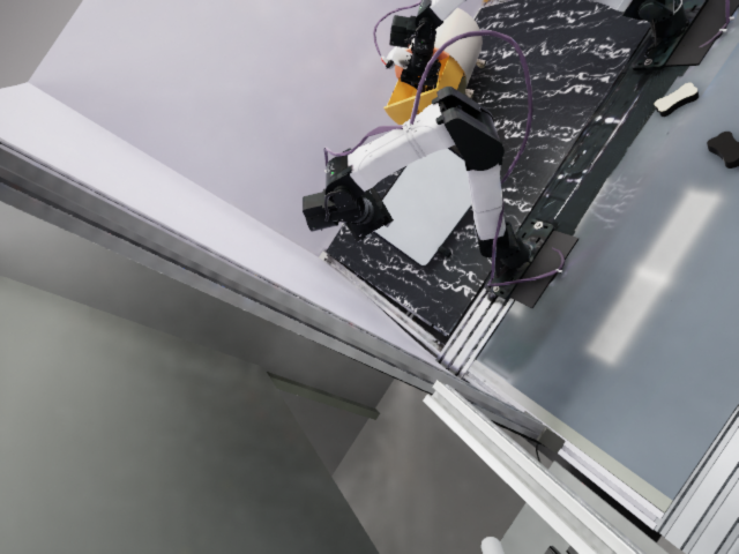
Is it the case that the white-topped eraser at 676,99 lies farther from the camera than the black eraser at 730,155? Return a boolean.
True
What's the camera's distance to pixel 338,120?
1437 mm.
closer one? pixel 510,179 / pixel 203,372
Pixel 510,179.
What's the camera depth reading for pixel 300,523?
887 mm.
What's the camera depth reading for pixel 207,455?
913 mm.
